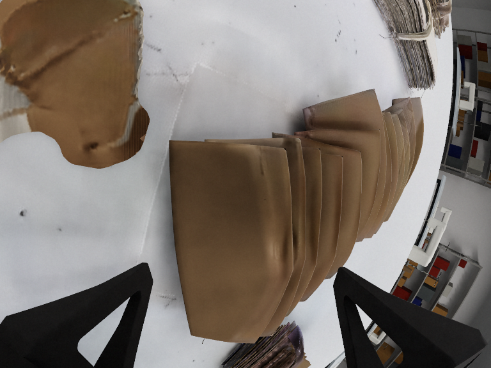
Operator: Looking at the image, does the surface at (282, 340) sit to the right of the end effector? Write 1 for yes and 0 for no.
Robot: 1
Operator: Could you tell me the side and height adjustment to line the gripper up with the surface at (326, 81)? No need to be exact. Answer in a sentence.
Robot: The gripper is lined up with the surface at (326, 81) once it moves 7 cm right and 10 cm up.
Operator: The surface at (282, 340) relative to the end effector axis, up/down, as seen from the wrist camera? No need to be exact. Answer in a sentence.
Robot: Looking through the wrist camera, the vertical separation between the gripper's forward line and the surface at (282, 340) is 15 cm down.
